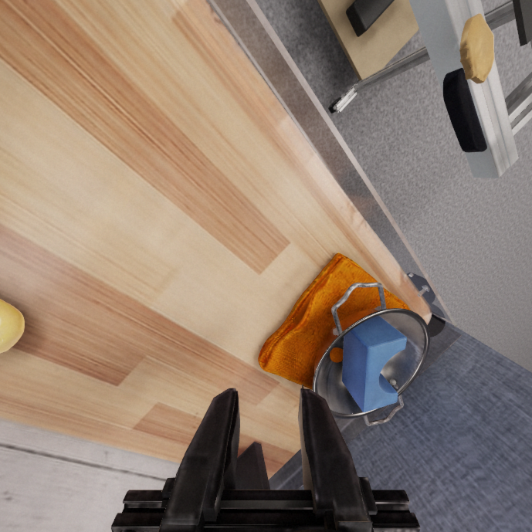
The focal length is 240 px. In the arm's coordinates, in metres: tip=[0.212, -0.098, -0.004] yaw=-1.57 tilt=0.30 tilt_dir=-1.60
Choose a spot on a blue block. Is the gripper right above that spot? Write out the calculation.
Blue block: at (375, 351)
Spot straight below the gripper: (248, 330)
Gap right in the picture ≈ 0.074 m
Gap up in the picture ≈ 0.002 m
Picture right, in the arm's axes = (cos(yaw), sin(yaw)) = (cos(-1.57), sin(-1.57)) = (0.001, -1.000)
Picture up, in the arm's axes = (-sin(yaw), cos(yaw)) = (1.000, 0.001)
Move = gap right × picture right + gap up × picture up = 0.074 × (0.001, -1.000) + 0.002 × (1.000, 0.001) = (0.002, -0.074) m
New position = tip + move = (0.212, -0.098) + (0.002, -0.074) = (0.214, -0.172) m
Length of the move = √(0.002² + (-0.074)²) = 0.074 m
Lined up (within 0.02 m)? 0.074 ≥ 0.02, so no
